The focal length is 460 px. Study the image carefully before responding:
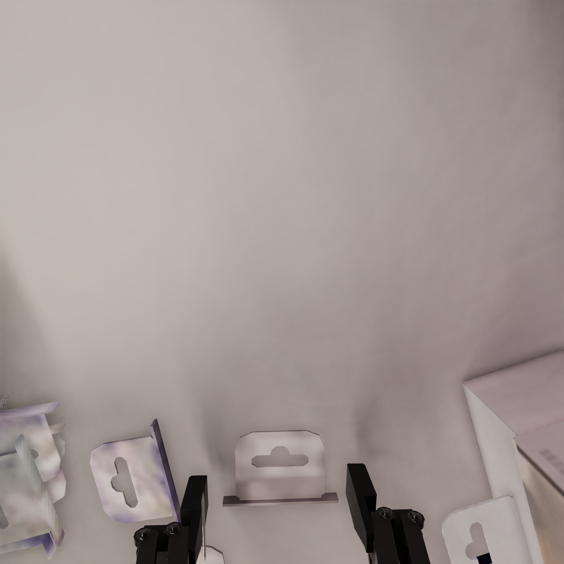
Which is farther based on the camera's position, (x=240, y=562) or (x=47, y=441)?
(x=240, y=562)

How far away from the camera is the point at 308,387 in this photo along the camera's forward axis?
205 millimetres

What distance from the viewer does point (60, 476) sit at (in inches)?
7.67

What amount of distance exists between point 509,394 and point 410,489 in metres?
0.068

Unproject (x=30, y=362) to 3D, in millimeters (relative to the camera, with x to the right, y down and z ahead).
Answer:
(-108, 35, 198)

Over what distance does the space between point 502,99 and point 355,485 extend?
0.163 m

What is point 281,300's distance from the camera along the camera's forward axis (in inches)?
7.75

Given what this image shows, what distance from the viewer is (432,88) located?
7.20 inches

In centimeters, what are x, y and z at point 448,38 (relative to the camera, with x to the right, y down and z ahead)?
(6.4, -9.5, 18.0)

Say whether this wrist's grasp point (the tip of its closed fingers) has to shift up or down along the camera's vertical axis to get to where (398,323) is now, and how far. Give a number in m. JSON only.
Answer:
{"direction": "up", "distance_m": 0.067}

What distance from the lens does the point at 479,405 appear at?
0.192 meters

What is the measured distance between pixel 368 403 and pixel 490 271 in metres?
0.078

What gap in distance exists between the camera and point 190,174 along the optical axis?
0.186 meters

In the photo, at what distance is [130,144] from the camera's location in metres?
0.183

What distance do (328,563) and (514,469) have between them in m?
0.103

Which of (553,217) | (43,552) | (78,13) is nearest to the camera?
(78,13)

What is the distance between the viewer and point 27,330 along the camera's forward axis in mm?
195

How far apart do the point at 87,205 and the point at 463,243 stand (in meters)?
0.156

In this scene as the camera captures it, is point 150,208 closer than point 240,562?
Yes

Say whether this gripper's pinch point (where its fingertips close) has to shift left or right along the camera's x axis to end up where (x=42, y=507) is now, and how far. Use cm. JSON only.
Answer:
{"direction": "left", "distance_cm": 9.5}

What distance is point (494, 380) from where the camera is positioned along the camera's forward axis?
199 millimetres

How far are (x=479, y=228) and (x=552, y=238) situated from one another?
0.032 m

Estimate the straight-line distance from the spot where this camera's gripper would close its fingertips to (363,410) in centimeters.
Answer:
5.0

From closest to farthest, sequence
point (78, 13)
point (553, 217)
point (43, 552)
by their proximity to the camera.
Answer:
1. point (78, 13)
2. point (553, 217)
3. point (43, 552)

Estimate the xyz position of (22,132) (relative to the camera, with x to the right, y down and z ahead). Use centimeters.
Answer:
(-10.1, -5.8, 18.1)

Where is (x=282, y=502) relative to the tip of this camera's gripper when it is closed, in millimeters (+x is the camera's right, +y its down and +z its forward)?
(2, 14, 15)
